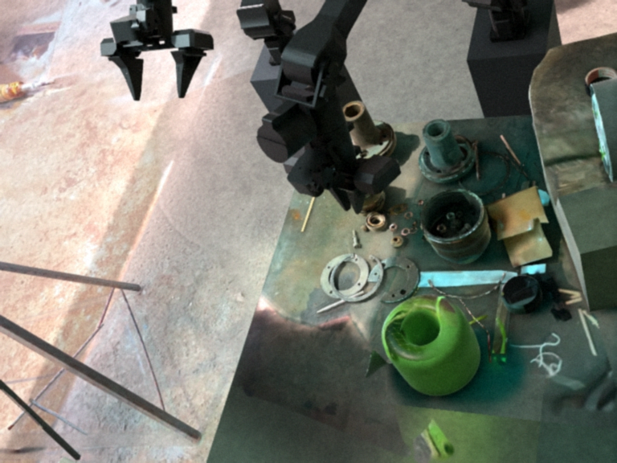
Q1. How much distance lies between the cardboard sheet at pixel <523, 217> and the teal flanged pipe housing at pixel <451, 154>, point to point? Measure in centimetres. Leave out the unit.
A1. 17.5

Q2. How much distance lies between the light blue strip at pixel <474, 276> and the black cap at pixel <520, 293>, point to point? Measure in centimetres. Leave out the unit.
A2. 8.9

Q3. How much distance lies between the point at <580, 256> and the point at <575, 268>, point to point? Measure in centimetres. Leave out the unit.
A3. 14.8

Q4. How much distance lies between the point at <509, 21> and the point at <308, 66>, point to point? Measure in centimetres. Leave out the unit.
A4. 51.4

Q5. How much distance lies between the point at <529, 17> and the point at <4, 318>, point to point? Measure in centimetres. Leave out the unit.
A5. 145.0

